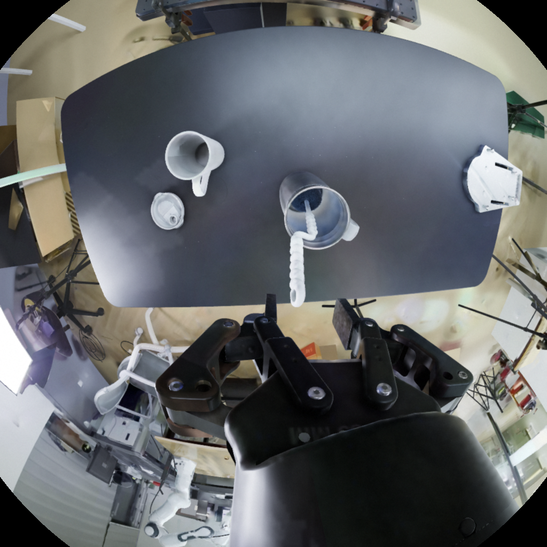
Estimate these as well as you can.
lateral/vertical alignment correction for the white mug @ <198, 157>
18.1 cm left and 17.5 cm up

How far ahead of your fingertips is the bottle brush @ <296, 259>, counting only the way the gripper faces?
8.7 cm

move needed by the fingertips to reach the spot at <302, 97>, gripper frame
4.1 cm right, 30.0 cm up and 32.7 cm forward

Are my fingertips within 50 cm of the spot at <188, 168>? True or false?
true

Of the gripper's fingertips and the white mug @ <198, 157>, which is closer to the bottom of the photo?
the gripper's fingertips

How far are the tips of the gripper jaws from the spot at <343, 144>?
41.6 cm

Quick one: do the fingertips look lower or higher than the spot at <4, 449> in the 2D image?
higher

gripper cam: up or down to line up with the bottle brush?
up

